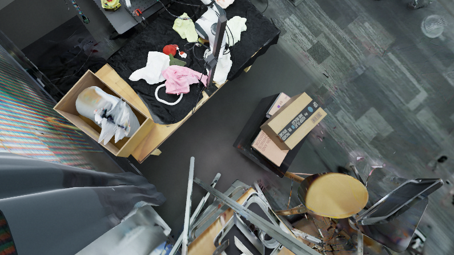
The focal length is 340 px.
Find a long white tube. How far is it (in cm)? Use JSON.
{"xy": [187, 222], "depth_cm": 202.7}
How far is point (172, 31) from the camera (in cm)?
212.4
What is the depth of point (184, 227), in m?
1.988
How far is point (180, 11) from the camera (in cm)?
215.2
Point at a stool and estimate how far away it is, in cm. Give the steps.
Position in the image: (331, 196)
Edges: (320, 215), (323, 172)
Size in the image = √((323 − 320)² + (215 − 172)²) = 43 px
Real size ≈ 26.5 cm
Distance from the camera = focal length × real size / size in the image = 340 × 26.5 / 43 = 209.5 cm
